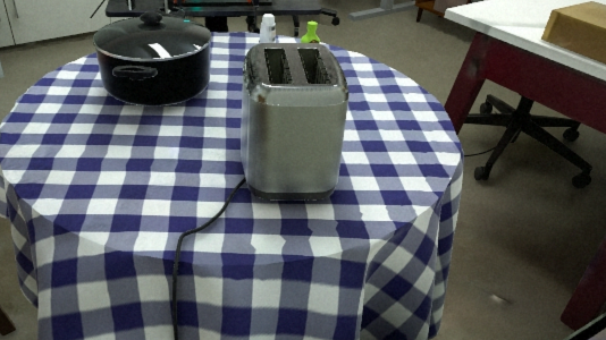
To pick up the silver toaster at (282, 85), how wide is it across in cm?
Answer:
16.2 cm
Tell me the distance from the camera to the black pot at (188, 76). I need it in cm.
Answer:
107.4 cm
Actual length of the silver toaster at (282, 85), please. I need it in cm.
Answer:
26.5 cm
